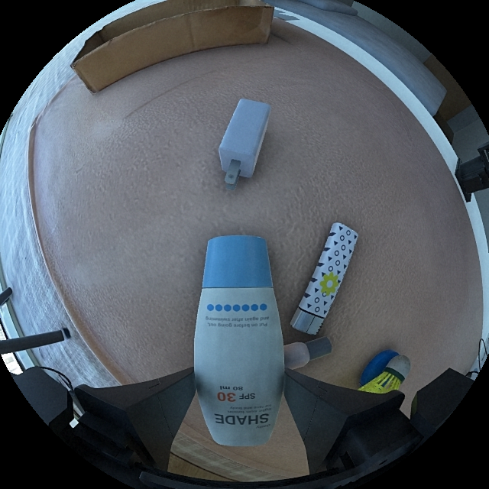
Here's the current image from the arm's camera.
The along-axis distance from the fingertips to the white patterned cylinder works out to 16 mm.
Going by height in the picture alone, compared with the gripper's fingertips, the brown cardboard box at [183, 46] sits higher.
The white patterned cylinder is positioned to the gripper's right.
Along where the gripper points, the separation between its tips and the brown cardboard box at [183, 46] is 12 mm.
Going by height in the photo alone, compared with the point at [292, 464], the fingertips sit higher.
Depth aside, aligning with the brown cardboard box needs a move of 76 mm to the left and 337 mm up.
